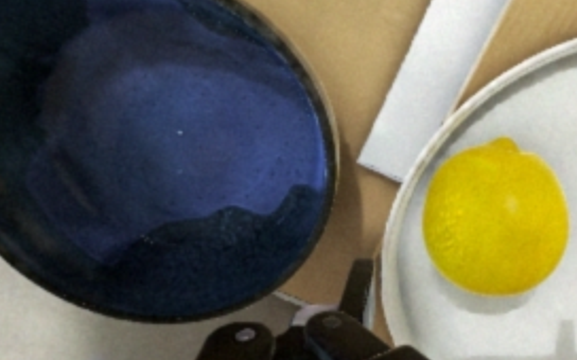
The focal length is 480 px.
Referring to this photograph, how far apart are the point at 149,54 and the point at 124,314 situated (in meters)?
0.14

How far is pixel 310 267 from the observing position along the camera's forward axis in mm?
325

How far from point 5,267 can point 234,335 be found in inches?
16.63

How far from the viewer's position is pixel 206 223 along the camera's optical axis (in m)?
0.31

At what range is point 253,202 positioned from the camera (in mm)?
303

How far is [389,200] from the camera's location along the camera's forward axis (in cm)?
29.2

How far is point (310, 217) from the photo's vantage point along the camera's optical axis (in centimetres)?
26.1

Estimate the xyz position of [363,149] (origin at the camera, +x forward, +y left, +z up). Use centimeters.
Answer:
(27.5, -4.8, 1.7)

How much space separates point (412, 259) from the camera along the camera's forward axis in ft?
0.84

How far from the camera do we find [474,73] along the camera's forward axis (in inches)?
8.63

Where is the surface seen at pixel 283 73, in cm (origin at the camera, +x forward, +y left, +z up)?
(26.9, -0.3, 5.7)

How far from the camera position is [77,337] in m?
0.43

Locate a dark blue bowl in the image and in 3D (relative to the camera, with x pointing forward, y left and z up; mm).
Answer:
(191, 96), at (294, 47, 46)

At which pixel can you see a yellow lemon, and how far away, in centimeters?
(478, 200), 17.8 centimeters
